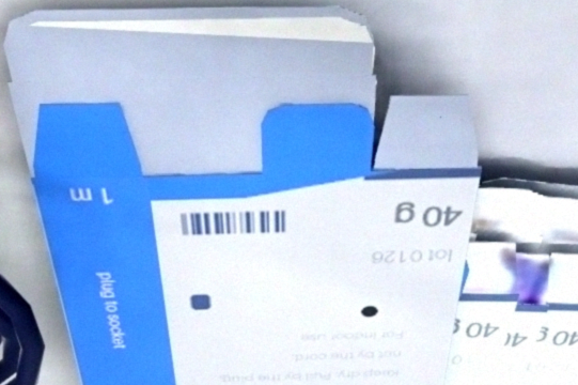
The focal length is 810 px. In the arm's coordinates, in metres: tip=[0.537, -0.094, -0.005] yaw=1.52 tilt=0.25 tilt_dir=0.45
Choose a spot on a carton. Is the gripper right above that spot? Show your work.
Carton: at (319, 27)
Where the gripper would land: (244, 170)
Offset right in the picture ≈ 0.014 m
Offset up in the picture ≈ 0.030 m
Picture right, in the arm's axes = (cos(yaw), sin(yaw)) = (cos(1.52), sin(1.52)) = (0.051, 0.999)
Picture up, in the arm's axes = (-sin(yaw), cos(yaw)) = (-0.999, 0.051)
Move = offset right * picture right + offset up * picture up = 0.014 * (0.051, 0.999) + 0.030 * (-0.999, 0.051) = (-0.029, 0.016) m
New position = tip + move = (0.537, -0.094) + (-0.029, 0.016) = (0.508, -0.078) m
Length of the move = sqrt((-0.029)^2 + 0.016^2) = 0.033 m
Lined up (within 0.02 m)? 0.033 >= 0.02, so no
